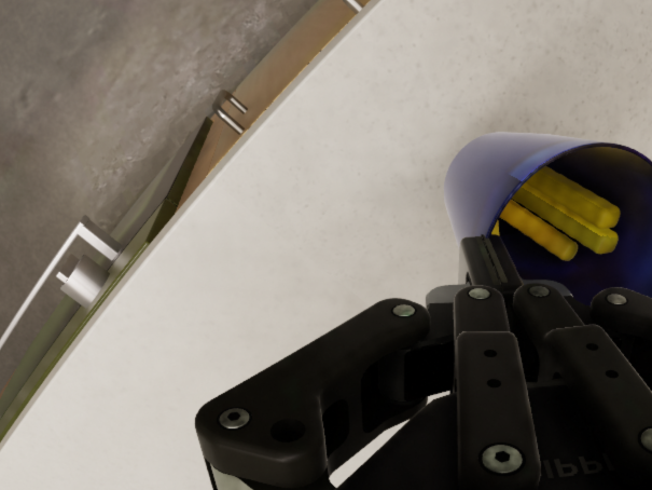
The yellow stick located at <601, 241> is at a depth of 195 mm.
The yellow stick located at <601, 241> and the spot at pixel <246, 205> sit about 174 mm from each other.
The range from the camera to the spot at pixel <622, 49> is 271 mm.
In this image, the depth of the spot at pixel <525, 477> is roughly 69 mm.
The depth gap between the spot at pixel <246, 205> and the farther spot at pixel <241, 51> is 791 mm.
As the crow flies, the spot at pixel <168, 22> to the spot at pixel <241, 51> is 165 mm.
Of the spot at pixel <94, 399> and the spot at pixel <168, 22>, the camera is farther from the spot at pixel <168, 22>.
The depth of the spot at pixel <234, 72> is 1094 mm.
